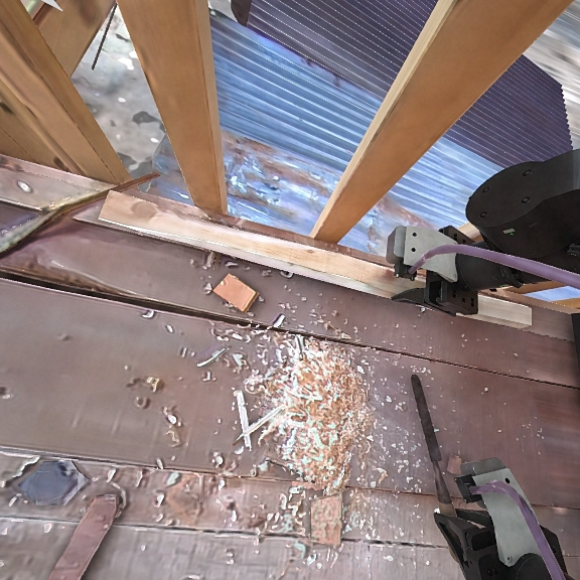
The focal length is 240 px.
[INFO] the wood offcut seen at (331, 527) physical width: 4.5 cm.
[INFO] less depth (the wood offcut seen at (331, 527) vs the reddish wood offcut seen at (82, 542)): The reddish wood offcut.
